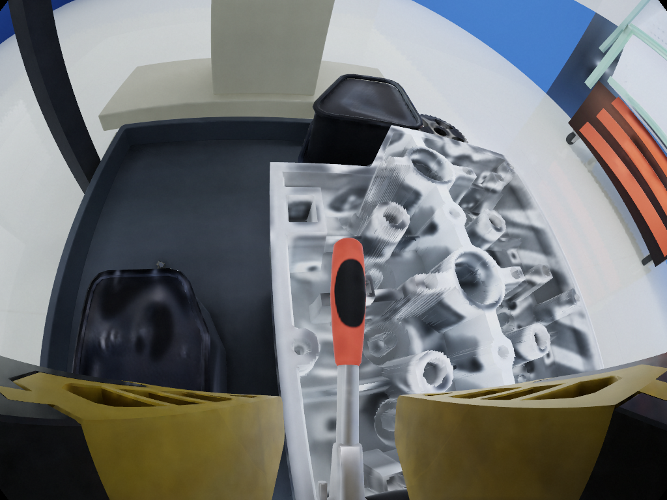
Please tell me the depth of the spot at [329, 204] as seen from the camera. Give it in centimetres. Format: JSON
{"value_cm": 18.6}
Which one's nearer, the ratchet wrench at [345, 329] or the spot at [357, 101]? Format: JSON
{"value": "ratchet wrench at [345, 329]"}
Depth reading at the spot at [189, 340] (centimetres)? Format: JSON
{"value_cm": 18.8}
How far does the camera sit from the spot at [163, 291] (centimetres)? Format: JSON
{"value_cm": 20.1}
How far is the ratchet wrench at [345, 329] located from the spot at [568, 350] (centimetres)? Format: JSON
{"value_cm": 19.8}
